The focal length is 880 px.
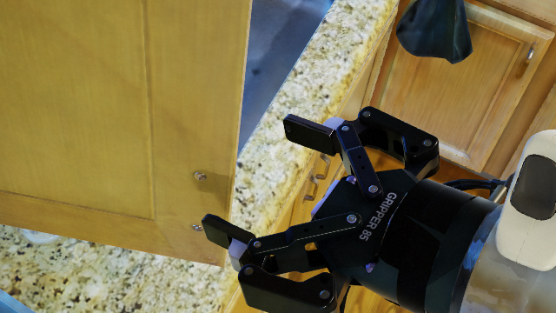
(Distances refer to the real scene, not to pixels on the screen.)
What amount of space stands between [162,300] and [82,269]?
0.12m

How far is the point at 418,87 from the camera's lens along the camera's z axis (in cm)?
219.4

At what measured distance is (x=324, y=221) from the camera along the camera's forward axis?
51.1 cm

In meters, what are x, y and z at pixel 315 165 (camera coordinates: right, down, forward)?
(0.074, 0.018, 1.720)

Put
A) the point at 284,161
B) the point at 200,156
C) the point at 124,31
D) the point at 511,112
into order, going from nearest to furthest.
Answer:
the point at 124,31 → the point at 200,156 → the point at 284,161 → the point at 511,112

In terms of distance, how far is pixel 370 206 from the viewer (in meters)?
0.52

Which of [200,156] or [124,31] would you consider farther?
[200,156]

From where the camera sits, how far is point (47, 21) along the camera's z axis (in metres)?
0.50

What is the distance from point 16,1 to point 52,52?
0.04 meters

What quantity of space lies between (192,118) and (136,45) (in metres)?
0.07

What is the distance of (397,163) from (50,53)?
199.9cm

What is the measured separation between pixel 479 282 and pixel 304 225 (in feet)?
0.36

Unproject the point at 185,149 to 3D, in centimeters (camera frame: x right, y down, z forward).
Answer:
(-6.2, -0.4, 58.6)

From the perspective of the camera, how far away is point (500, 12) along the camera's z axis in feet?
6.20

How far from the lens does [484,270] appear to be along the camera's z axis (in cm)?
44.9

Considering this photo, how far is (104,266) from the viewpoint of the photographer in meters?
1.25

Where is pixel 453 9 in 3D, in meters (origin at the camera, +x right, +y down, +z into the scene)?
(0.370, -0.311, 1.852)

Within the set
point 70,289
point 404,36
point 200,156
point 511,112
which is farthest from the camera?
point 511,112

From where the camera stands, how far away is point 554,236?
43.8cm

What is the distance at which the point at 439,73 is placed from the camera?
2121 mm

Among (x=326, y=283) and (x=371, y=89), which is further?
(x=371, y=89)

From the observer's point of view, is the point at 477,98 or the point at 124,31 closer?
the point at 124,31

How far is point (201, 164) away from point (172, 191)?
0.05 metres
